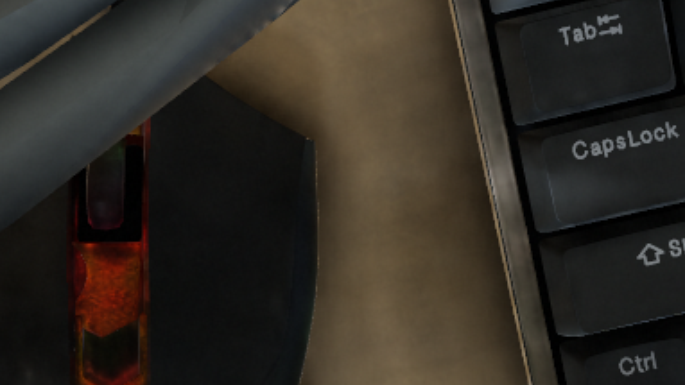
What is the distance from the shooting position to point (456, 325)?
0.802ft

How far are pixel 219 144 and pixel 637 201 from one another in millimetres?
72

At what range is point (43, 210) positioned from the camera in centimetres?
21.4

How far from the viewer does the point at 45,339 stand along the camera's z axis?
0.685 feet

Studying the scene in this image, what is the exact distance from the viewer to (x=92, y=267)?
0.690 feet

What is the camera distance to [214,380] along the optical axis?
211 millimetres

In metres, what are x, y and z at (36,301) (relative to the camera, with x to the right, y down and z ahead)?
(-0.052, 0.018, 0.210)

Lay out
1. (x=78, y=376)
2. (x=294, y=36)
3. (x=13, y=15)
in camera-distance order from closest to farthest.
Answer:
(x=13, y=15) < (x=78, y=376) < (x=294, y=36)

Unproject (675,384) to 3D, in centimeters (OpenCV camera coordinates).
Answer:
(5.6, 3.2, 21.4)

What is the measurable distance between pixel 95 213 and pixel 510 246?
71 mm

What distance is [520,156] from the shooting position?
223mm

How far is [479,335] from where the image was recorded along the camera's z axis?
0.804 ft

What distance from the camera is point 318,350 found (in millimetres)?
245

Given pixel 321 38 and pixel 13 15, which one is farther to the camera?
pixel 321 38

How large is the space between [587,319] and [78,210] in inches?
3.46

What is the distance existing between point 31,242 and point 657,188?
105 mm

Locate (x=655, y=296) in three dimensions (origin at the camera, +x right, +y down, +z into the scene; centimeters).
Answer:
(5.2, 1.7, 21.1)

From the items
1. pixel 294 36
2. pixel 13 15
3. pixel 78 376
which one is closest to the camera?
pixel 13 15

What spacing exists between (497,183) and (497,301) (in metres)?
0.036

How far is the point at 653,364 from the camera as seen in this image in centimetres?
21.5

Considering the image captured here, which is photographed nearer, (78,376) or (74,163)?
(74,163)

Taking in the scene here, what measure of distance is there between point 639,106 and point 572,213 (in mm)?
22

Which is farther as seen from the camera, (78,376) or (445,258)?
(445,258)
